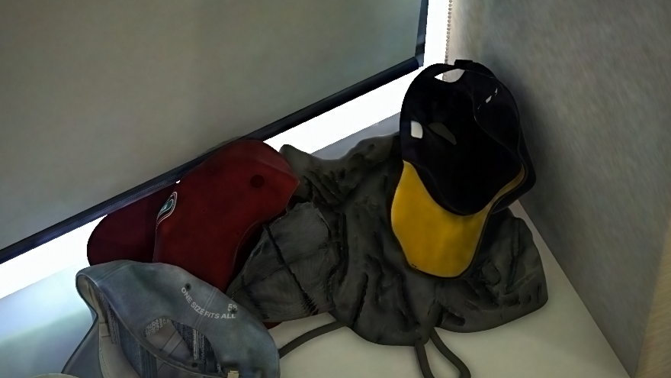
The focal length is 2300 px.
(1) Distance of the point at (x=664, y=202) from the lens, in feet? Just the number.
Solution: 6.9
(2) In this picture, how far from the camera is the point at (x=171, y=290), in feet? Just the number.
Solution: 7.5
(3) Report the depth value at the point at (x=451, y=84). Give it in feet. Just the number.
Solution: 8.0
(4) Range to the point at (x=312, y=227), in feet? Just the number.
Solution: 7.7
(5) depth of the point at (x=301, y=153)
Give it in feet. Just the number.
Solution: 7.9
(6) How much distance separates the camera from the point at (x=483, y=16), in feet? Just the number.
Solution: 7.8
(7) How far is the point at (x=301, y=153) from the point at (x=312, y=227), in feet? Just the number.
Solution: 0.3
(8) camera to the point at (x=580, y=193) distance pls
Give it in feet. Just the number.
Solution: 7.5
